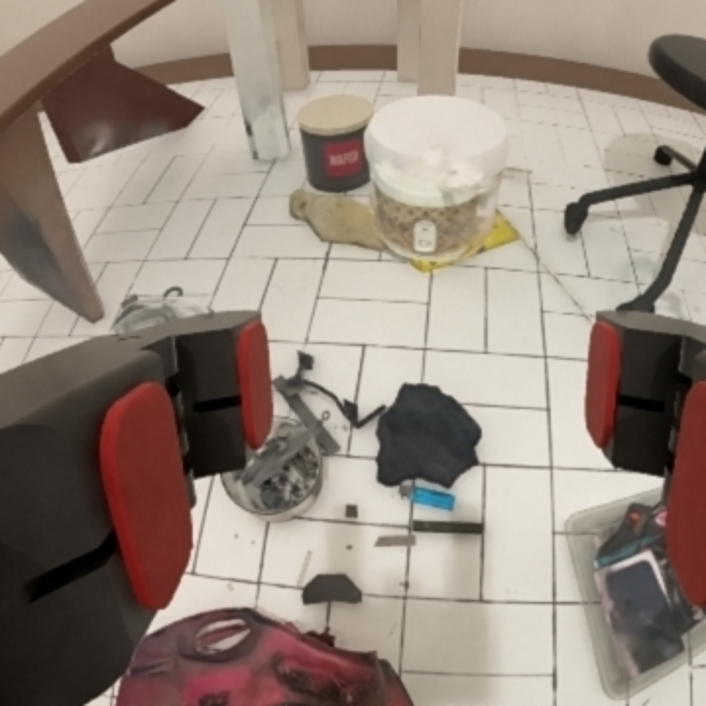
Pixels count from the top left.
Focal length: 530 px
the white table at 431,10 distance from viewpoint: 39.1 in
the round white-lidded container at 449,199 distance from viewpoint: 32.0 in
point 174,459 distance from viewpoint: 3.5 in
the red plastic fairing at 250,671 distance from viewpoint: 22.2 in
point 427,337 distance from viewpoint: 34.2 in
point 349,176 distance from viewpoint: 43.1 in
